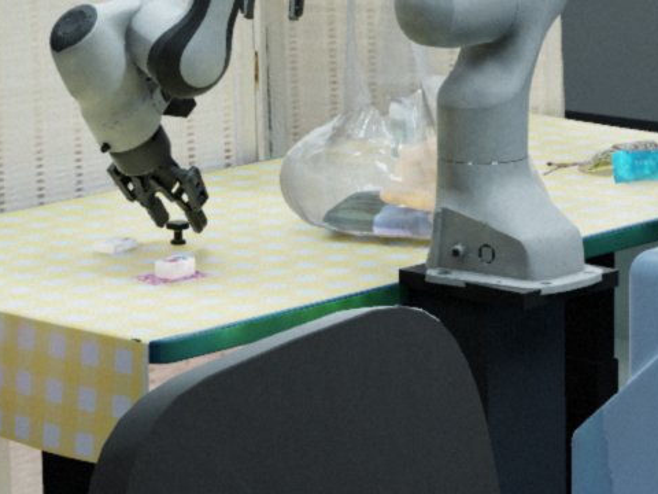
Give an estimate of the distance between the small block at (170, 272) and the small white eraser at (117, 243). In feet, please. Digits only.
0.6
Compare the small block at (170, 272) with the spot at (246, 148): which one is closer to the camera?
small block at (170, 272)
What's the distance to the small white eraser at (117, 243) from the camera position, in feet? Digits only.
14.4
